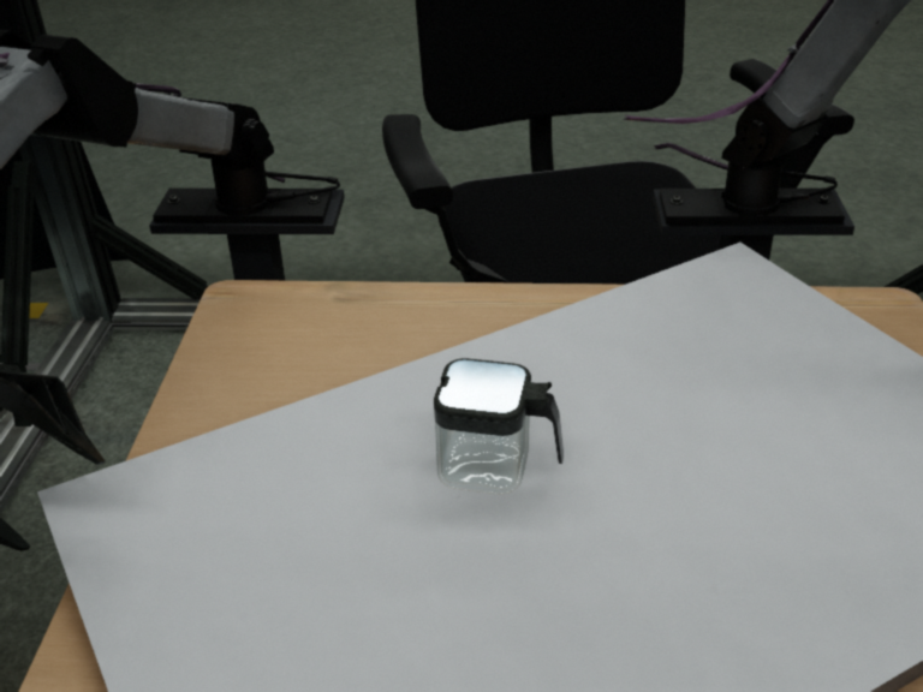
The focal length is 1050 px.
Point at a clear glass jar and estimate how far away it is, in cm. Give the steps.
Position in the image: (495, 439)
Edge pixels: (498, 361), (498, 493)
Span in the image = 493 - 361 = 132 px
True span: about 11.2 cm
Depth = focal length * true span / span in the image = 1050 * 11.2 / 132 = 89.1 cm
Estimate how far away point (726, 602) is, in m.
0.79
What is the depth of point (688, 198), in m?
1.28
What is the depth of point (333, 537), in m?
0.86
